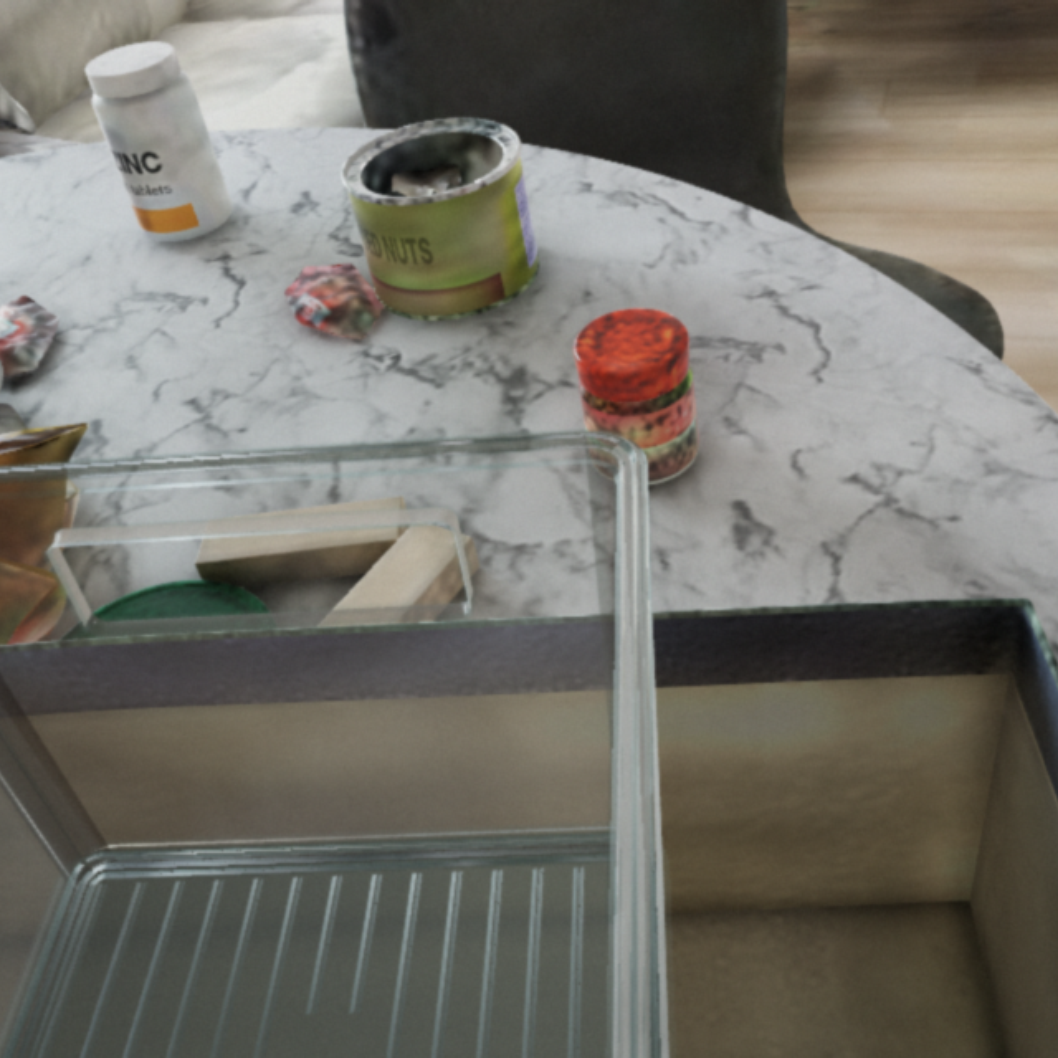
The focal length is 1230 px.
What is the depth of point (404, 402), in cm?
54.0
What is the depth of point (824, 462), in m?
0.47
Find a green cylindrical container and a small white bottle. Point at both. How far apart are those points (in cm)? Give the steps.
Green cylindrical container: pixel (412, 223), depth ≈ 55.5 cm
Small white bottle: pixel (159, 108), depth ≈ 64.0 cm
Offset in the image plane ≈ 16.5 cm
Depth offset = 64.0 - 55.5 = 8.5 cm
Straight-line distance = √(offset in the image plane² + depth offset²) = √(16.5² + 8.5²) = 18.6 cm
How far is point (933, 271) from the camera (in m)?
1.10
